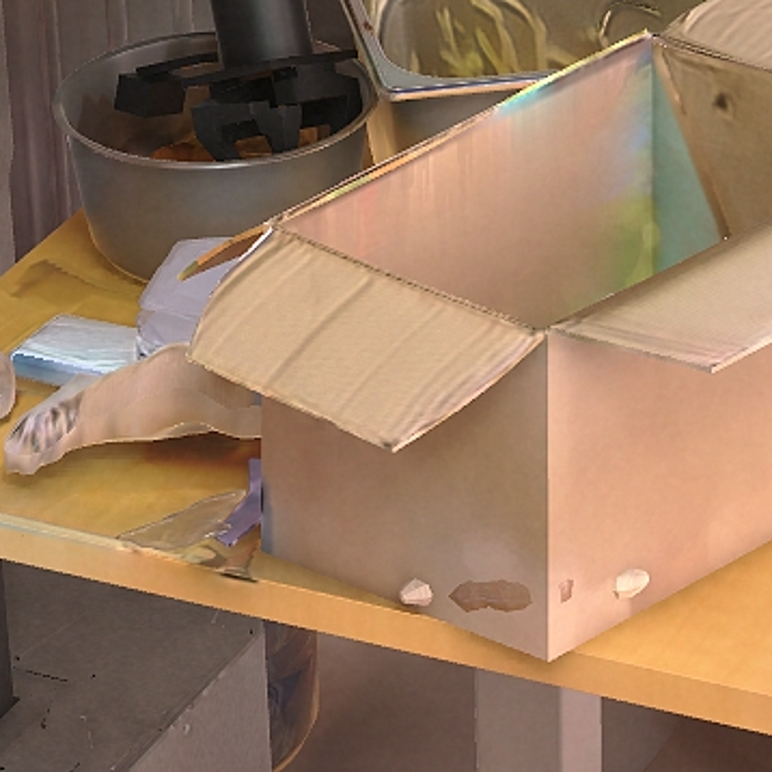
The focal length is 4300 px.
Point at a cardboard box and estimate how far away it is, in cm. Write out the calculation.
Pixel: (419, 290)
Opposite edges: (503, 101), (736, 558)
Apparent size = √((736 − 503)² + (558 − 101)²) = 513 px
True size ≈ 28.3 cm
Distance = focal length × true size / apparent size = 4300 × 28.3 / 513 = 237.2 cm
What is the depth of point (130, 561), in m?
2.357
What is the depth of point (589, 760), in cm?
267.5
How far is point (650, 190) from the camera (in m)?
2.479
